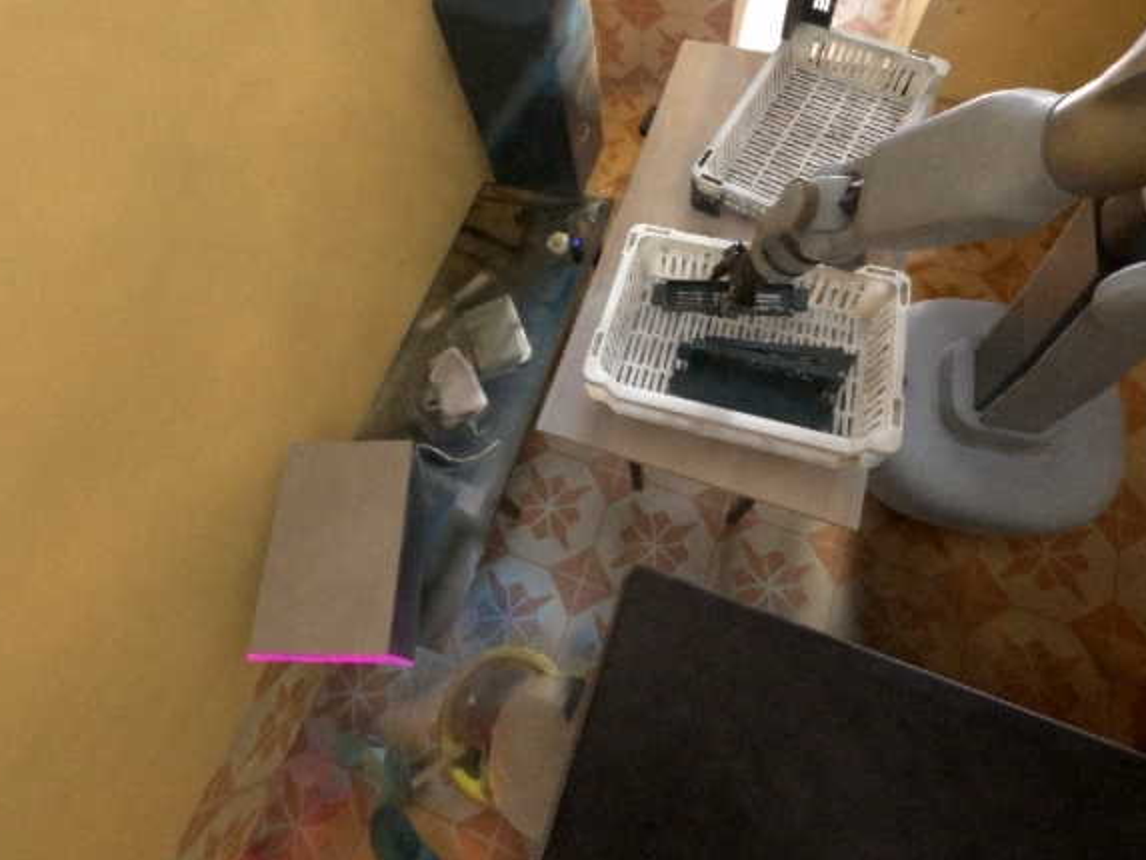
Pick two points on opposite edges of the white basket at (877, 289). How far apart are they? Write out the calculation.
True size ≈ 41.4 cm
Edges: (604, 315), (903, 370)
Apparent size = sqrt((903 - 604)^2 + (370 - 315)^2) = 304 px
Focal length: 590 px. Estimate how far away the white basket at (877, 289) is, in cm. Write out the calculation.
Depth = focal length * true size / apparent size = 590 * 41.4 / 304 = 80.3 cm
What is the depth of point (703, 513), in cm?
160.9
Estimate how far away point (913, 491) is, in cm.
135.3
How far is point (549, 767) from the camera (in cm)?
124.3
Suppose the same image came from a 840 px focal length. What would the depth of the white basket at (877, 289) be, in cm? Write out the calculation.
Depth = focal length * true size / apparent size = 840 * 41.4 / 304 = 114.4 cm
